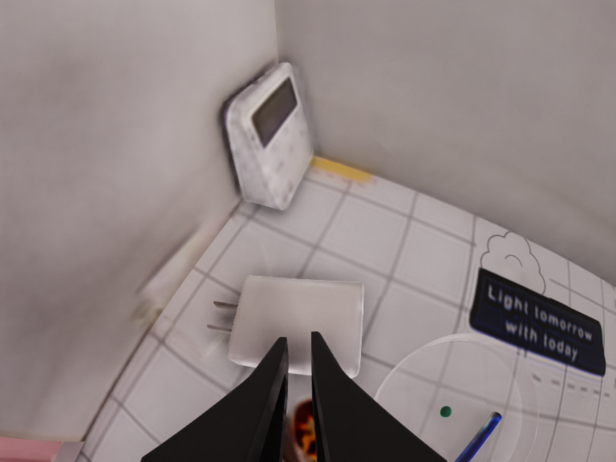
the white digital timer near (270, 132) camera range: 155 mm
depth reading for the bright blue ink cartridge near (468, 456): 90 mm
distance camera to point (612, 212): 109 mm
